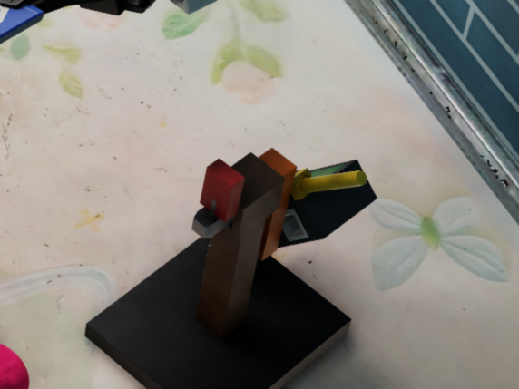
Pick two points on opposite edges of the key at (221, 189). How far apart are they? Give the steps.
Physical size ≈ 2.5 cm
Edges: (203, 186), (241, 194)
Size in pixels = √((241 − 203)² + (194 − 186)²) = 39 px
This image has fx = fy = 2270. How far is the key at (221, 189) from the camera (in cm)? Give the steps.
Distance = focal length × physical size ÷ size in pixels = 2270 × 2.5 ÷ 39 = 145.5 cm
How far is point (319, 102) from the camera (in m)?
1.73
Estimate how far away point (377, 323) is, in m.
1.58
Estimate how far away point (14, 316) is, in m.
1.56
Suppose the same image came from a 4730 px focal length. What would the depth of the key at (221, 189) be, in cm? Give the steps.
Distance = focal length × physical size ÷ size in pixels = 4730 × 2.5 ÷ 39 = 303.2 cm
